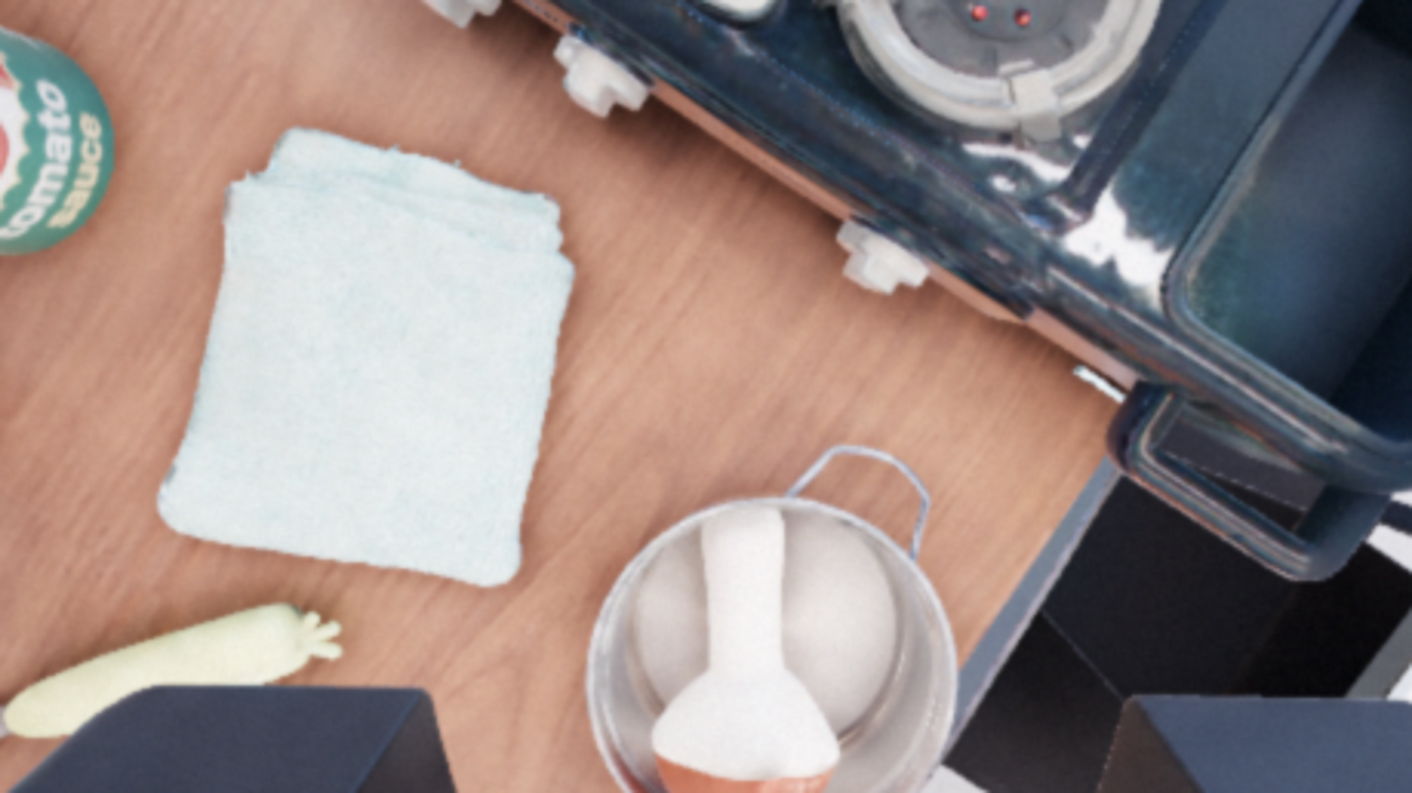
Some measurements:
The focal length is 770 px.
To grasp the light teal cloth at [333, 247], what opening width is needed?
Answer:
9.8 centimetres
